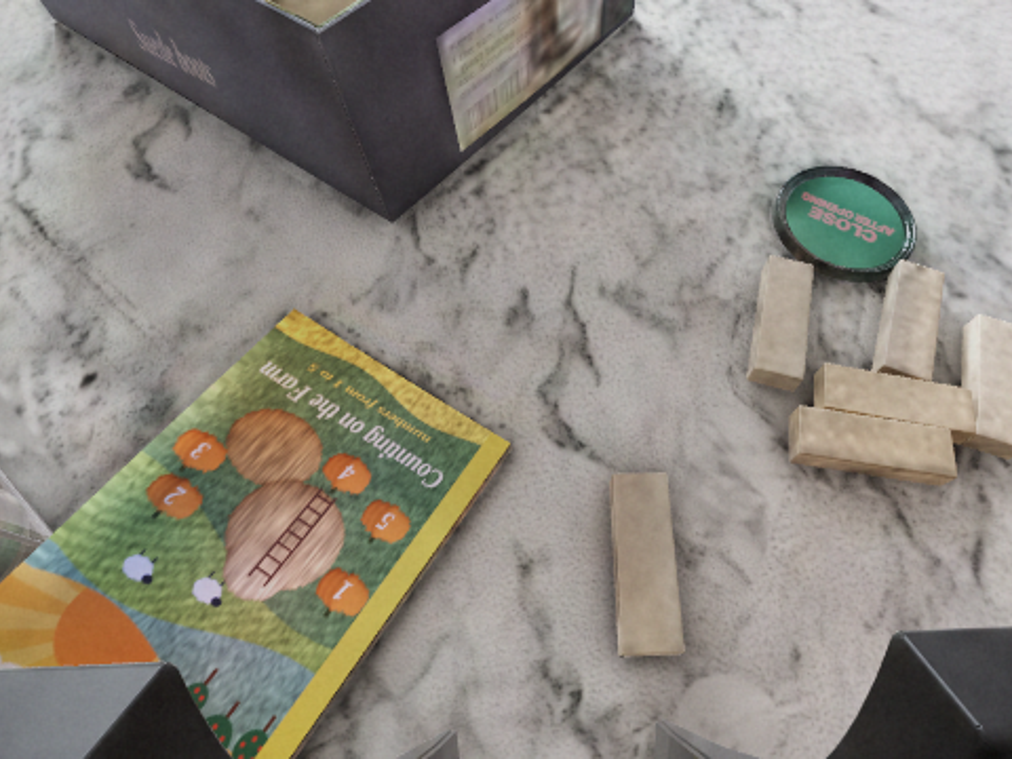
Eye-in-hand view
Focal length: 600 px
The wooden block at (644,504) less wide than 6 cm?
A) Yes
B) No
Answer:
A
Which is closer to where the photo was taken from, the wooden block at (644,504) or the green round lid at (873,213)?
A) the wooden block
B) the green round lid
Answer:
A
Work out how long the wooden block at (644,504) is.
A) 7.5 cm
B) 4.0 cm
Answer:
A
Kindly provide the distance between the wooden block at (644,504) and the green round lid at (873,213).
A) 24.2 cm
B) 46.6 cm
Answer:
A
